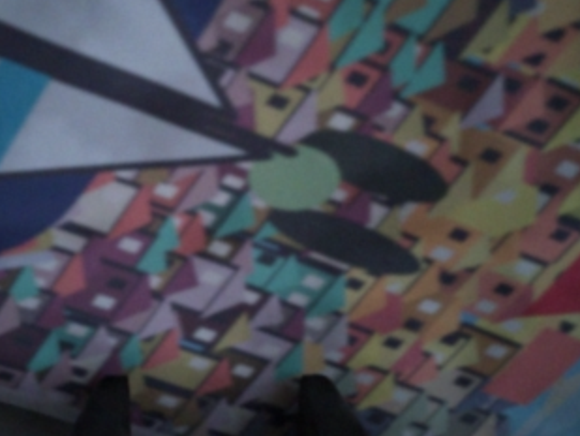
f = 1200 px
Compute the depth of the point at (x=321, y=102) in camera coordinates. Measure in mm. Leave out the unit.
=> 119
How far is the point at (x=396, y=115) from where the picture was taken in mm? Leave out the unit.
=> 121
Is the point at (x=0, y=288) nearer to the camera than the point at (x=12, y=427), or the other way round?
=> point at (x=0, y=288)
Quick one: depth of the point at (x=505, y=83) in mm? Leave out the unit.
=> 120
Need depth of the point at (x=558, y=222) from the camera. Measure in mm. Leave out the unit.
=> 131
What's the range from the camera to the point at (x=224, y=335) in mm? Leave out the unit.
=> 138
